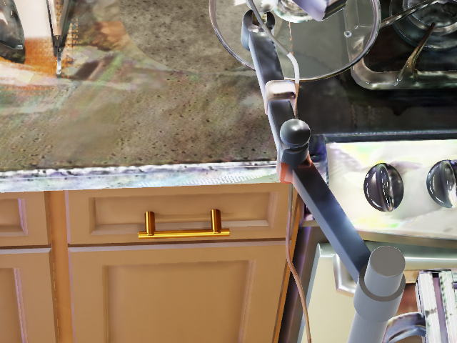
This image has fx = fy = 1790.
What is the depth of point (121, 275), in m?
2.293
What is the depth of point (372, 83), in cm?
206.3
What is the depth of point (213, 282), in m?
2.322
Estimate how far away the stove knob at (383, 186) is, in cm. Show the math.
True span: about 5.7 cm
Edges: (383, 162), (383, 212)
Apparent span = 212 - 162 = 50 px
Depth = focal length * true span / apparent span = 1790 * 5.7 / 50 = 204.1 cm
